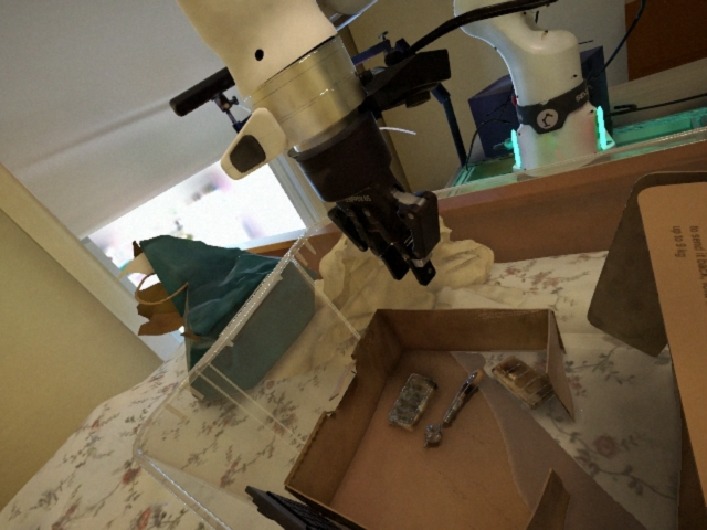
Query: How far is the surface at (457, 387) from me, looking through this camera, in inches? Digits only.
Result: 19
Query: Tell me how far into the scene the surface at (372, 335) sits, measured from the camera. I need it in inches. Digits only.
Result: 22
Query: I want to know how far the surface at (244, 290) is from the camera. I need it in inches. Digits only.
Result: 22
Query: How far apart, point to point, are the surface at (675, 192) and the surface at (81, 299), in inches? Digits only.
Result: 53
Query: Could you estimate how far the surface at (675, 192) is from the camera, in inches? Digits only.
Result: 10
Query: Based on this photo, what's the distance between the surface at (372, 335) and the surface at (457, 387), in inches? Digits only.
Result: 6
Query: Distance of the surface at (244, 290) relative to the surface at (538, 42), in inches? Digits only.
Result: 26
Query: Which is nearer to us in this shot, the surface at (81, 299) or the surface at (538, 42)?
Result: surface at (538, 42)
